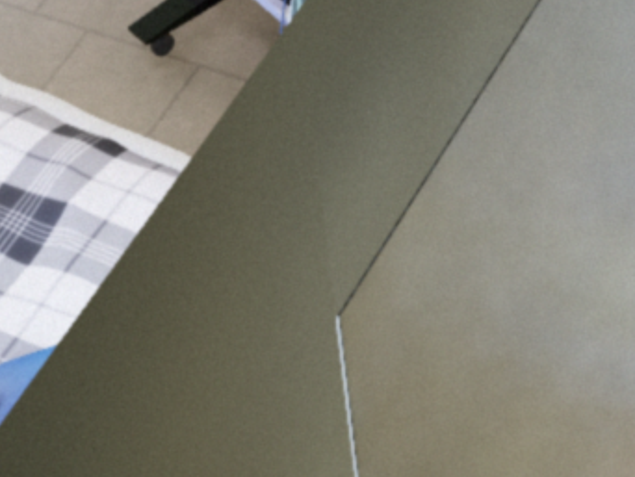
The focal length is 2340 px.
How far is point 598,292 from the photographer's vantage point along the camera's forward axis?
10.766ft

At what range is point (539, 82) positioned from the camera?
2724mm

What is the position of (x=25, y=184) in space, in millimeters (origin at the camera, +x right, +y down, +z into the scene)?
(-551, -101, 4397)

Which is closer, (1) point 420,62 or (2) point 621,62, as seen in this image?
(1) point 420,62

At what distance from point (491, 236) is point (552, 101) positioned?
0.19 metres

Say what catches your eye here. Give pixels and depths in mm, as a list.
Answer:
- sliding door [543,335]: 3084 mm

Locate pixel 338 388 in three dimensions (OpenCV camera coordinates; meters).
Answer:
(0.022, 0.156, 2.424)

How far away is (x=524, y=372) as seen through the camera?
305.8 cm

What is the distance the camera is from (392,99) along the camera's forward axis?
2.30 meters

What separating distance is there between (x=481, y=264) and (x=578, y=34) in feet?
1.01

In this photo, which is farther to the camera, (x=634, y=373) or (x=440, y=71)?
(x=634, y=373)

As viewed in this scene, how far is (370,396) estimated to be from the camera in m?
2.52

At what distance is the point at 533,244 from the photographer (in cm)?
291.1

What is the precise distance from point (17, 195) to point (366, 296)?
2.06 metres

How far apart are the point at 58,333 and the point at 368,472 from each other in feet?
5.36

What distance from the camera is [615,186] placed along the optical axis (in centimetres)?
318.4

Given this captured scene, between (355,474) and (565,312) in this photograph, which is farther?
(565,312)

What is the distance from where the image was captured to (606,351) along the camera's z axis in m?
3.43
